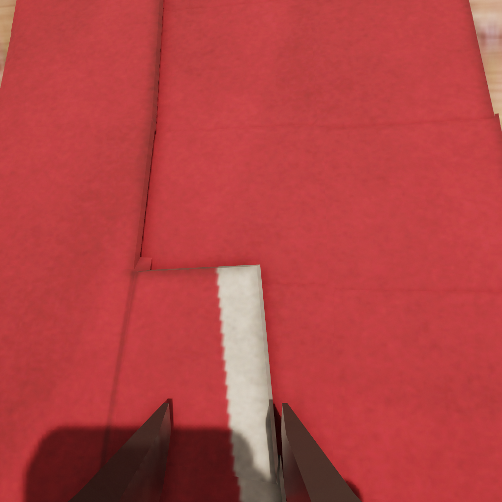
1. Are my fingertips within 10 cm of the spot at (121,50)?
No.
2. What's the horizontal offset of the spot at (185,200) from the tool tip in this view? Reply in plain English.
Close to 2.0 cm left.
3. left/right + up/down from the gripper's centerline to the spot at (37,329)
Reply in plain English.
It needs 7.4 cm left and 0.6 cm up.
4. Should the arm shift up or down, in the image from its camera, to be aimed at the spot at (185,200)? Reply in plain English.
Needs to go up.
